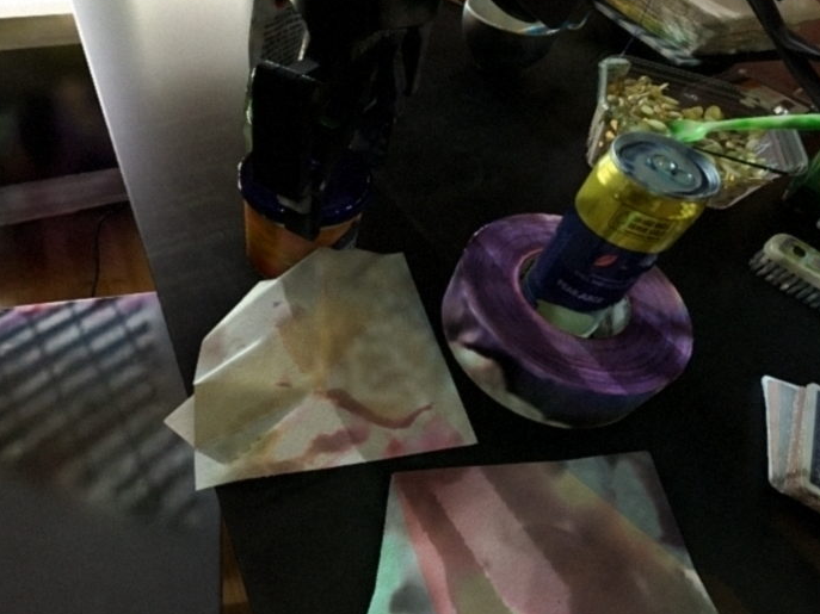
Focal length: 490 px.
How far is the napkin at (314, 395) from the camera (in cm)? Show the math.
True span ≈ 12.6 cm
Endpoints: (293, 267), (327, 467)
Span in the image = √((327 − 293)² + (467 − 267)²) = 203 px
Distance = focal length × true span / span in the image = 490 × 12.6 / 203 = 30.4 cm
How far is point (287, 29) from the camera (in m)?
0.39
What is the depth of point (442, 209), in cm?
43.3
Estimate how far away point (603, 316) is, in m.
0.31
